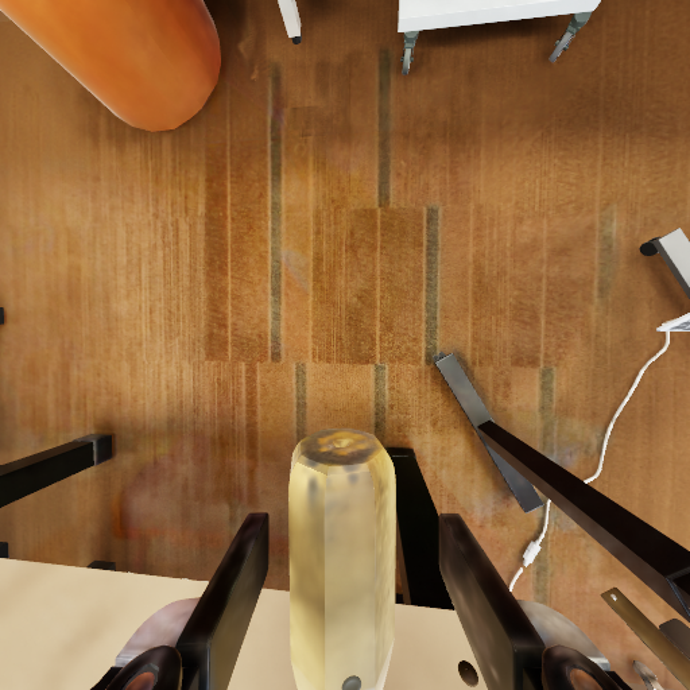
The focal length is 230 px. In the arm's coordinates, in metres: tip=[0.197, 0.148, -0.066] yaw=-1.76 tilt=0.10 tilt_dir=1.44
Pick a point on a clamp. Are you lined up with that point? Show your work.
Clamp: pixel (671, 643)
Spot straight below the gripper: (354, 508)
Offset right in the picture ≈ 0.275 m
Offset up in the picture ≈ -0.196 m
Picture right, in the arm's axes = (cos(yaw), sin(yaw)) = (cos(-1.76), sin(-1.76)) = (-0.188, -0.982)
Picture up, in the arm's axes = (-sin(yaw), cos(yaw)) = (0.982, -0.188)
Move = offset right * picture right + offset up * picture up = 0.275 * (-0.188, -0.982) + (-0.196) * (0.982, -0.188) = (-0.244, -0.233) m
New position = tip + move = (0.197, 0.148) + (-0.244, -0.233) = (-0.047, -0.085) m
Distance to move = sqrt((-0.244)^2 + (-0.233)^2) = 0.337 m
Lined up (within 0.02 m)? 0.337 >= 0.02, so no
